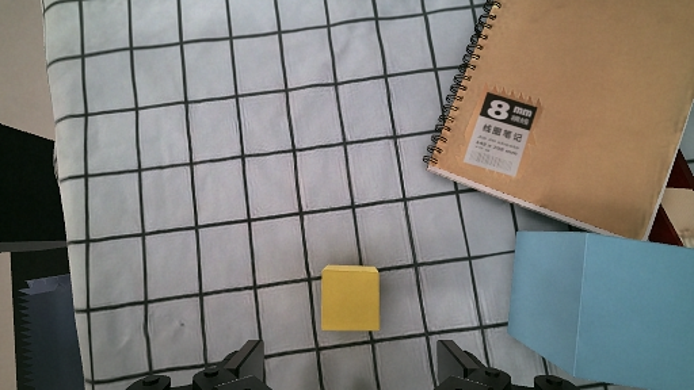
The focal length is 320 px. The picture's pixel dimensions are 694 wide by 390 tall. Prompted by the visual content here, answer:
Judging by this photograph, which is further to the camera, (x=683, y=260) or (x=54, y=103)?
(x=54, y=103)

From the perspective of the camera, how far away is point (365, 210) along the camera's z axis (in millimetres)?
236

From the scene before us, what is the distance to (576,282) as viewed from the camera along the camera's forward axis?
0.164 metres

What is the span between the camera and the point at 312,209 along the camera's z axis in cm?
23.6

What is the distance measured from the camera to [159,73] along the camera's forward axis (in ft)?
0.814

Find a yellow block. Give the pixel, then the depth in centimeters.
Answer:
(355, 305), 19.2 centimeters

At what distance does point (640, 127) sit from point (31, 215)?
62.6cm

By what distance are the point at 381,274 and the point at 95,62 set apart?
0.270m

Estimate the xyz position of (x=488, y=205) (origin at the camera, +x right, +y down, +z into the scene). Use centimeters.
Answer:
(10.3, 0.7, 23.5)

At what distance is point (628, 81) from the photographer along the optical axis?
224 millimetres

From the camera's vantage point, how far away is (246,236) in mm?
234

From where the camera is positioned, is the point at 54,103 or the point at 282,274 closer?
the point at 282,274

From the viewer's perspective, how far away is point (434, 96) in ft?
0.802

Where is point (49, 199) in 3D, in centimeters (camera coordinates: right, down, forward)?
(-39.8, 0.6, 43.3)

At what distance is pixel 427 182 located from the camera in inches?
9.36

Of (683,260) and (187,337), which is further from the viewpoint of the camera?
(187,337)

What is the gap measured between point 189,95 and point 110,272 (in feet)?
0.458

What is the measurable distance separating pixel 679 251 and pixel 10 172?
0.613 meters
